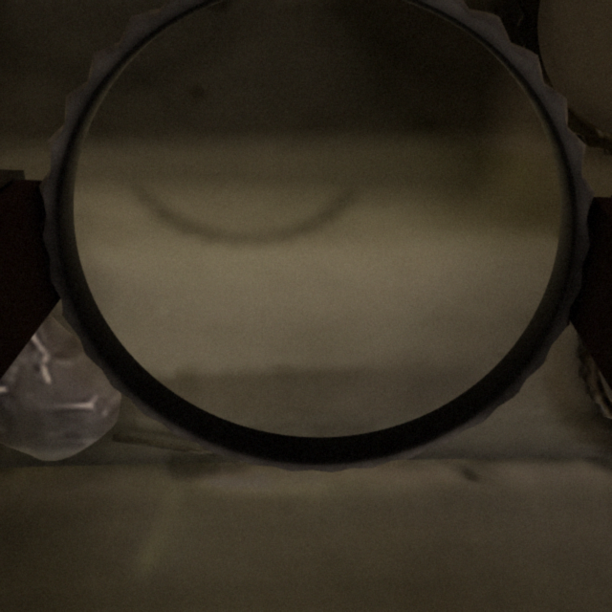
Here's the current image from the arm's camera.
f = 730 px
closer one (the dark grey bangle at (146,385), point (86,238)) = dark grey bangle at (146,385)
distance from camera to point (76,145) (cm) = 7.8
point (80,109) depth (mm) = 74
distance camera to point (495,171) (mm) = 153
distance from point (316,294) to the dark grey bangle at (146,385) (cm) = 7.9
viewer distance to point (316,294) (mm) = 167
